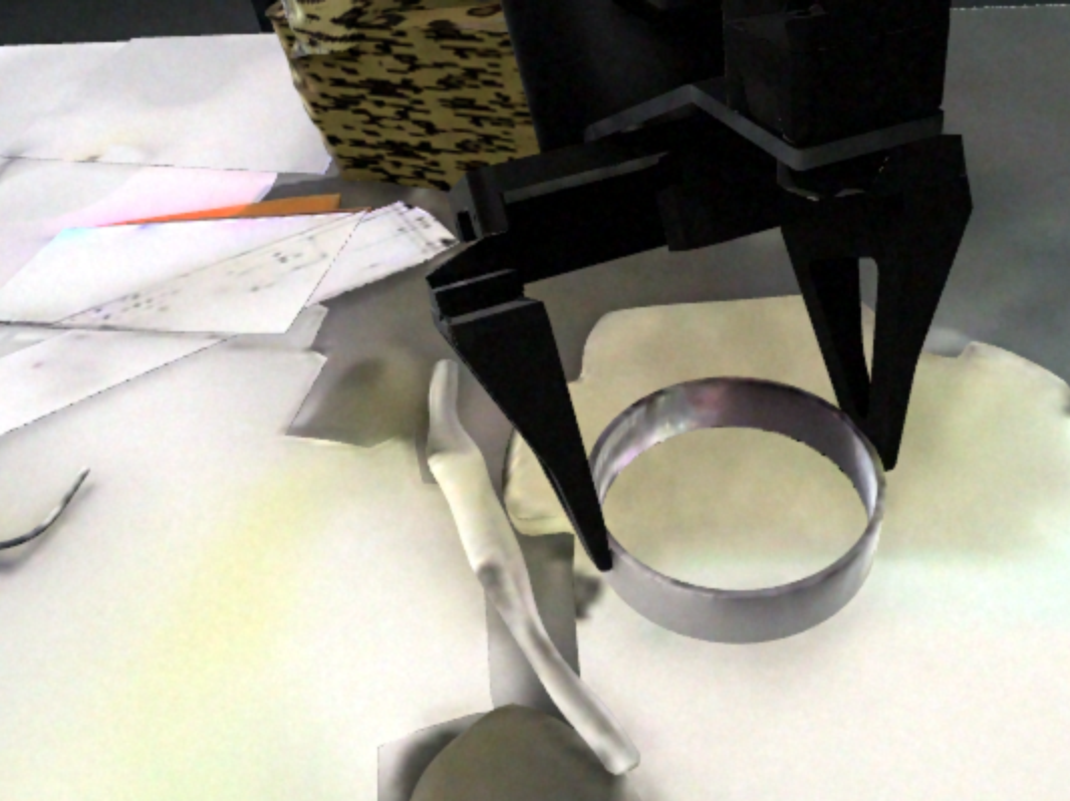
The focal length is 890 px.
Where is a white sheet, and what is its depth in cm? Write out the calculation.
Pixel: (141, 284)
Edges: (2, 288), (326, 270)
Apparent span = sqrt((326 - 2)^2 + (288 - 270)^2) = 324 px
True span: about 16.3 cm
Depth = focal length * true span / apparent span = 890 * 16.3 / 324 = 44.8 cm
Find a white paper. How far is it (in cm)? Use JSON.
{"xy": [53, 364], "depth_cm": 38.5}
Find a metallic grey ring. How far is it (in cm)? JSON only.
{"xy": [649, 599], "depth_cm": 22.6}
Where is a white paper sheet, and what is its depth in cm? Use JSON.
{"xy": [229, 103], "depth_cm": 59.2}
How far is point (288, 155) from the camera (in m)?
0.524
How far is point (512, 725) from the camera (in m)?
0.231
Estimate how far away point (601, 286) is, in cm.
39.9
